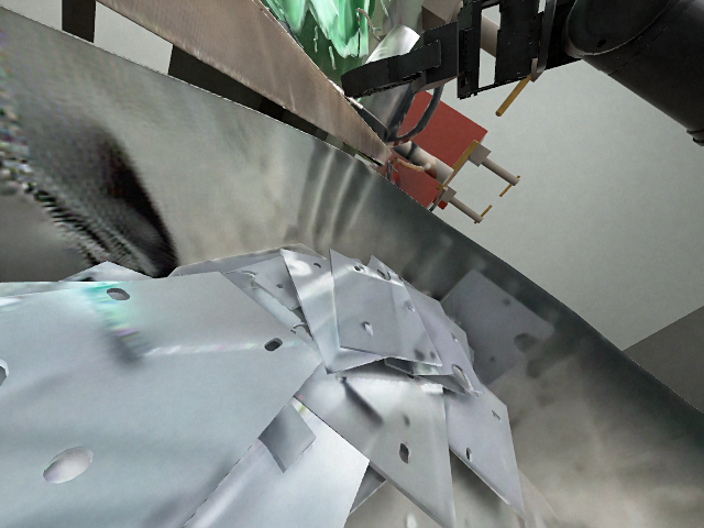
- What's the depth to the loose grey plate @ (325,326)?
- 9.2 centimetres
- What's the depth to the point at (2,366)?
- 3.8 centimetres
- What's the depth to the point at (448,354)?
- 13.1 centimetres
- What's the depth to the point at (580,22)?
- 24.6 centimetres
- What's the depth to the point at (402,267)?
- 19.1 centimetres
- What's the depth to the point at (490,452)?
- 11.6 centimetres
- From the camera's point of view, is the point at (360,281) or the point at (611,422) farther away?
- the point at (611,422)
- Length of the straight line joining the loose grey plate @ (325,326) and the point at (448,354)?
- 8.3 centimetres
